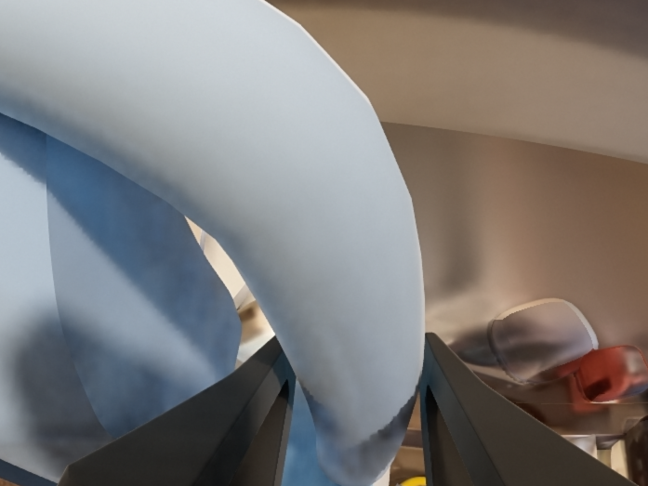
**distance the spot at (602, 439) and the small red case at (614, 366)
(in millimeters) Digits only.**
95

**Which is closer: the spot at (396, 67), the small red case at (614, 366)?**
small red case at (614, 366)

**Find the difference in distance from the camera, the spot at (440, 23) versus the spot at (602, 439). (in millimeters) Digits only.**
380

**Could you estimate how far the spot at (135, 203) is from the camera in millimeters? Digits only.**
88

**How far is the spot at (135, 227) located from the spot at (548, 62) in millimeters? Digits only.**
948

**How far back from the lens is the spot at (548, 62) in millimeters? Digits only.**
777

